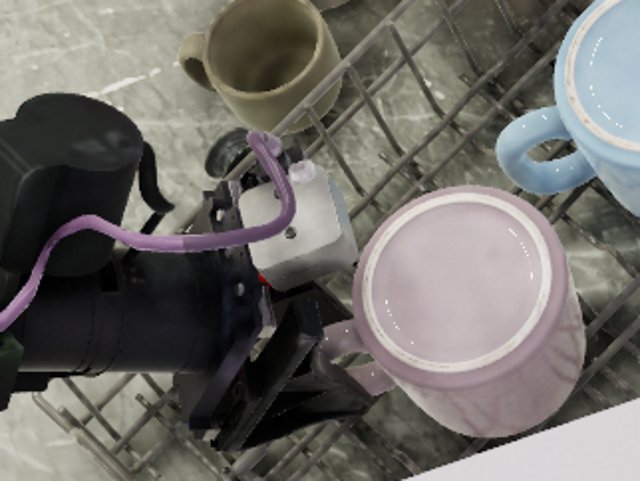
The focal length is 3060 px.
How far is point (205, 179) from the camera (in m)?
1.601
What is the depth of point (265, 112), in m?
1.562
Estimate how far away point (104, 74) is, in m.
1.648
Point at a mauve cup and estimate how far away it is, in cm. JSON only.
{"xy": [505, 362], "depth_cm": 139.9}
